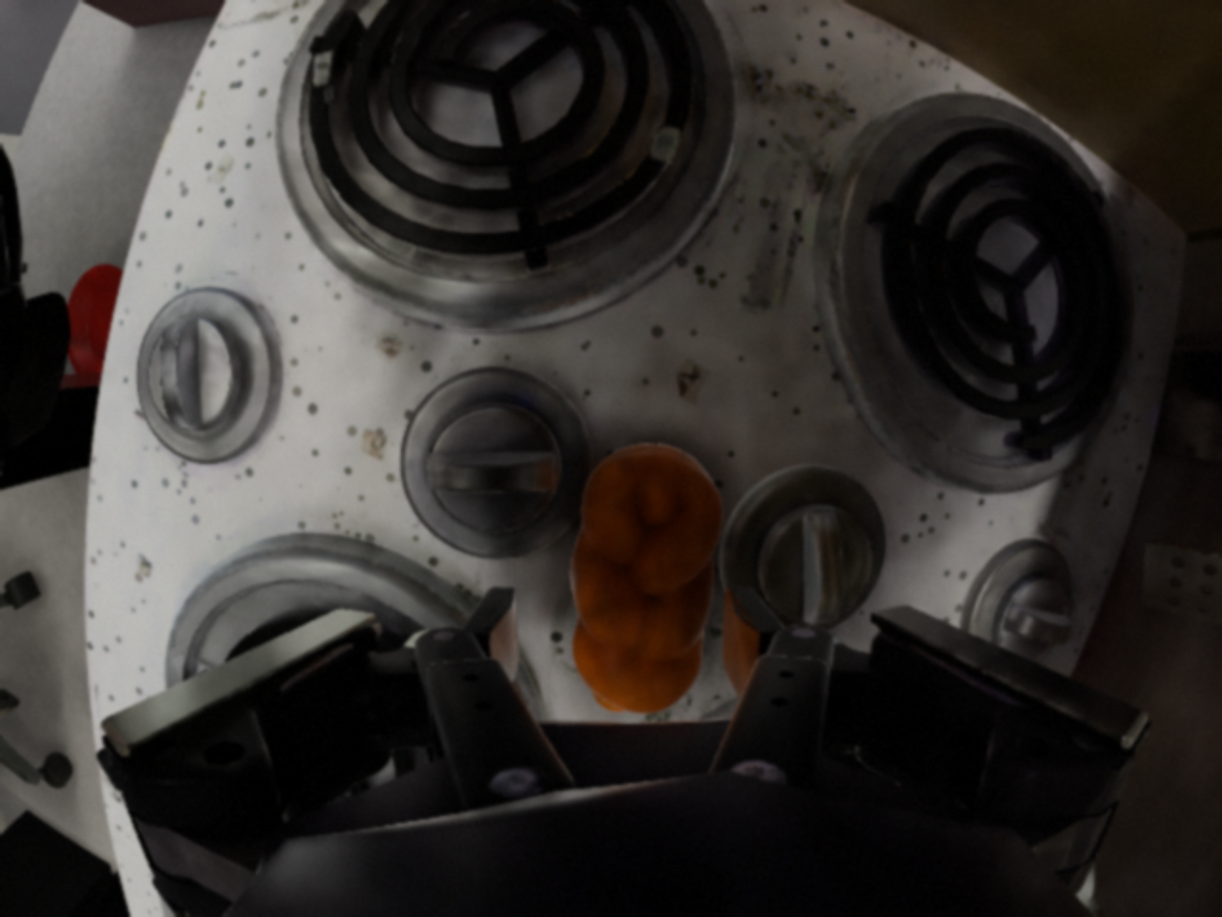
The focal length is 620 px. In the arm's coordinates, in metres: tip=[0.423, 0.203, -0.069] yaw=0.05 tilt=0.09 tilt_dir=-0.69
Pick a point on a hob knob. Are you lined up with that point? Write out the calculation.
Hob knob: at (793, 574)
Where the gripper would land: (617, 594)
Error right in the image ≈ 0.049 m
Error up in the image ≈ 0.009 m
Image right, in the arm's axes = (cos(yaw), sin(yaw)) = (cos(0.05), sin(0.05)) = (0.999, 0.050)
Image up, in the arm's axes = (-sin(yaw), cos(yaw)) = (-0.050, 0.999)
Move = error right * image right + error up * image up = 0.049 * (0.999, 0.050) + 0.009 * (-0.050, 0.999) = (0.049, 0.011) m
Target = tip + move = (0.423, 0.203) + (0.049, 0.011) = (0.472, 0.214) m
Distance to move = sqrt(0.049^2 + 0.011^2) = 0.050 m
Lined up (within 0.02 m)? 0.050 >= 0.02, so no
